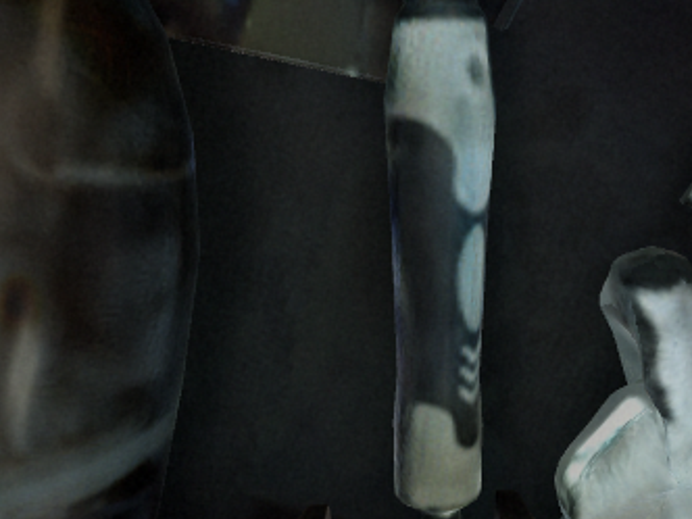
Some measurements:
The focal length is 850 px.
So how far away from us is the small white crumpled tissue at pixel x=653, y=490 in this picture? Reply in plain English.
12.9 cm, roughly.
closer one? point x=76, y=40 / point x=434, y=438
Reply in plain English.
I'd say point x=76, y=40.
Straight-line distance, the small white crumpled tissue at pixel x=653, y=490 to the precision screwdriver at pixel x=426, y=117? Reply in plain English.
My estimate is 6.9 cm.
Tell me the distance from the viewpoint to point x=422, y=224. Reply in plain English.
It's 13.4 cm away.
